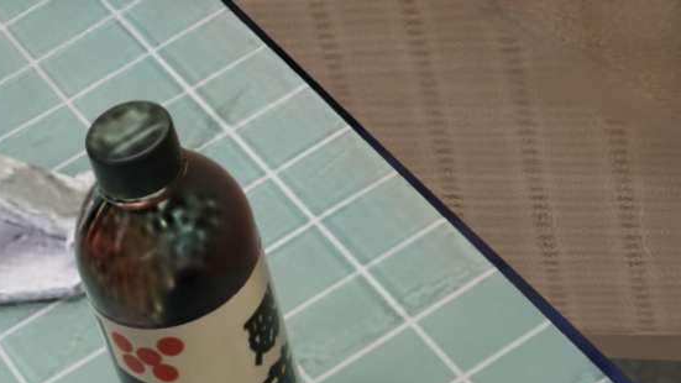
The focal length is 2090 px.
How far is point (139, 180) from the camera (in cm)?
66.8
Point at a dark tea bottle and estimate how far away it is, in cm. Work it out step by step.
Pixel: (235, 353)
Edge pixels: (117, 377), (285, 321)
Apparent span = √((285 − 117)² + (377 − 321)²) = 177 px
Physical span ≈ 6.2 cm
Distance from the camera = focal length × physical span ÷ apparent span = 2090 × 6.2 ÷ 177 = 73.2 cm
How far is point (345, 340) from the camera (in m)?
0.84
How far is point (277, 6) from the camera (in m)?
1.49
